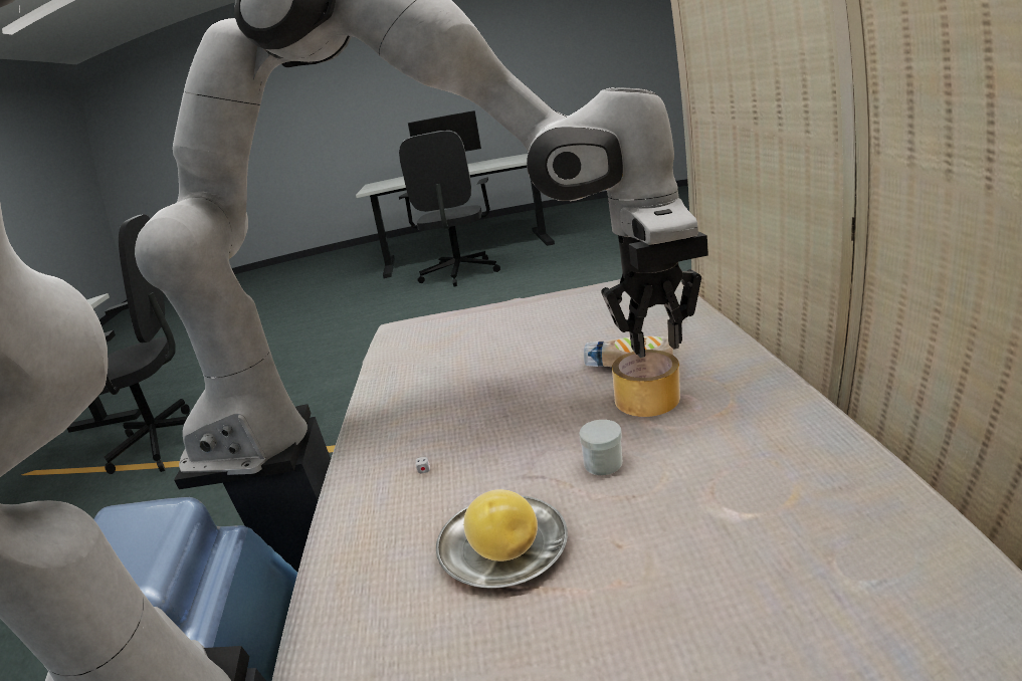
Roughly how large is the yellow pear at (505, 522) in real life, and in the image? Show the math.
Physical size: about 7.0 cm
Opposite edges: (468, 541), (532, 509)
Apparent size = sqrt((532 - 468)^2 + (541 - 509)^2) = 72 px
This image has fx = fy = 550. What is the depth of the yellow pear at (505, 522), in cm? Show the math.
Depth = focal length * physical size / apparent size = 550 * 7.0 / 72 = 53.5 cm
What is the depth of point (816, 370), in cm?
87.9
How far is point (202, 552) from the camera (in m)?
0.600
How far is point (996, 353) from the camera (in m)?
0.499
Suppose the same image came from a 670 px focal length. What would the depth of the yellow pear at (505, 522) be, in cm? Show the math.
Depth = focal length * physical size / apparent size = 670 * 7.0 / 72 = 65.1 cm
